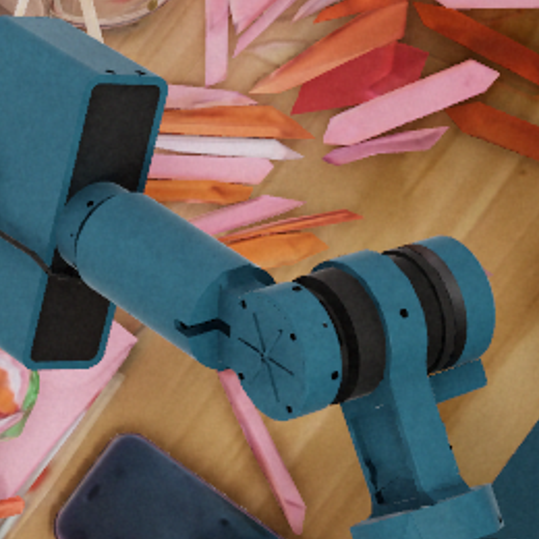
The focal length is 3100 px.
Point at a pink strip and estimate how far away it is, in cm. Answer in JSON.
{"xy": [363, 121], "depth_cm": 168.7}
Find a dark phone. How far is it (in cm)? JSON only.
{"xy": [173, 523], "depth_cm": 165.7}
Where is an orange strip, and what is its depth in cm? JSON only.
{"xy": [218, 193], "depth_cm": 168.2}
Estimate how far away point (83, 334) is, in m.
1.420
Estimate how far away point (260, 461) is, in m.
1.666
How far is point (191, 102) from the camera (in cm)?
168.7
